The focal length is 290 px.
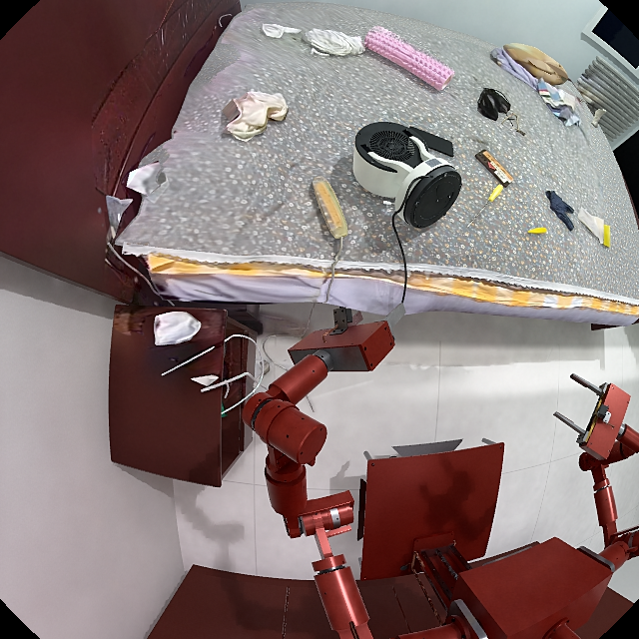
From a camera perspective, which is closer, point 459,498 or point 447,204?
point 447,204

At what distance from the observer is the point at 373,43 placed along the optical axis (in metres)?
0.796

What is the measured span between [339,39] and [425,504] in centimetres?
185.0

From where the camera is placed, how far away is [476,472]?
2.941 feet

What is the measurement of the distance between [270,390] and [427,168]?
58.0cm

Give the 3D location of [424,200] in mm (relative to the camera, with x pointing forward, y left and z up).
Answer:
(630, -252, 286)

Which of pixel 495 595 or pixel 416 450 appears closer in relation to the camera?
pixel 495 595

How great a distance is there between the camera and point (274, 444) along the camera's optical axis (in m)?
0.310

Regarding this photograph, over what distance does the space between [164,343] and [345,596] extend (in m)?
0.720

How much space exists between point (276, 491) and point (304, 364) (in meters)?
0.186

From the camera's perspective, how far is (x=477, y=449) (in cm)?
91.0

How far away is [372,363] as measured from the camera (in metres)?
0.392

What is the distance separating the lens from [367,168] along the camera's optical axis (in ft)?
2.232

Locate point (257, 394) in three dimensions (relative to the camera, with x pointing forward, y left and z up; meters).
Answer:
(0.349, 0.077, -0.094)

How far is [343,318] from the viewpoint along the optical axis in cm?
47.2

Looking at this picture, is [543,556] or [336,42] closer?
[543,556]

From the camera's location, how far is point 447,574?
664 millimetres
